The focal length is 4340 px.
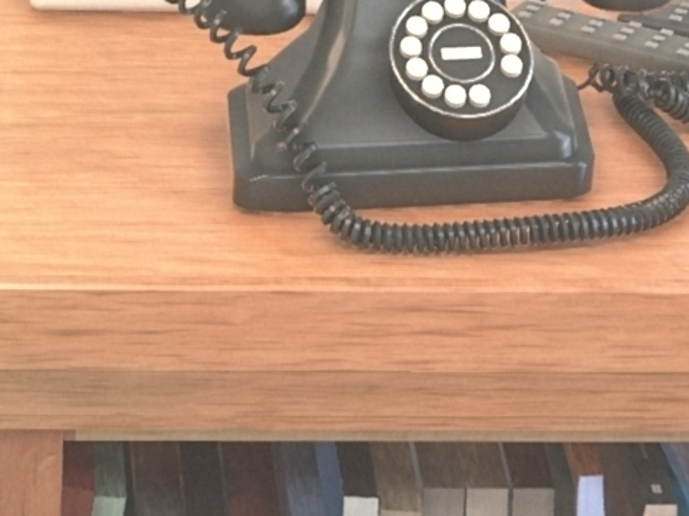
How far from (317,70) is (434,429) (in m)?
0.201

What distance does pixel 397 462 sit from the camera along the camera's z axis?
2492 mm

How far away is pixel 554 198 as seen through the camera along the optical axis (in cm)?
231.8

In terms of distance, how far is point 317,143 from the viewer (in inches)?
89.00

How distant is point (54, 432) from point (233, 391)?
96 mm

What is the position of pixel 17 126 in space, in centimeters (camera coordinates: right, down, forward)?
(-17.8, -7.2, 237.8)

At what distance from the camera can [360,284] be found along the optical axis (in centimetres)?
222.1

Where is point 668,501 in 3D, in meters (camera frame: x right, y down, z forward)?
(0.179, 0.134, 2.397)

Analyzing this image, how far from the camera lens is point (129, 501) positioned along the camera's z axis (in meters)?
2.502

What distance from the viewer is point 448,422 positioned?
2266mm

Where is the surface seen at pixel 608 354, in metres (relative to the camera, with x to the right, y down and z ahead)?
(0.136, 0.050, 2.246)

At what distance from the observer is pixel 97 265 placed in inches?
87.63

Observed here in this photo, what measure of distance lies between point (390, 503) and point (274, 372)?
0.234 m

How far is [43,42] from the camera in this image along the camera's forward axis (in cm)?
248.6

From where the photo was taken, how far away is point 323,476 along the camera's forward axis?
2521 mm
